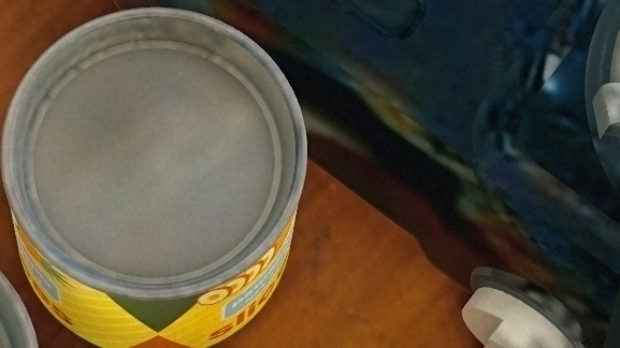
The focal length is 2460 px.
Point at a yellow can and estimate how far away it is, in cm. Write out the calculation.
Position in the image: (190, 203)
Opposite edges: (2, 177), (305, 177)
Size in pixels = 305 - 2 = 303 px
Real size: about 6.5 cm
Depth = focal length * real size / size in pixels = 2460 * 6.5 / 303 = 52.8 cm
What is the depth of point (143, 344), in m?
0.558
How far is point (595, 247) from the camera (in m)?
0.541
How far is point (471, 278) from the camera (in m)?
0.564
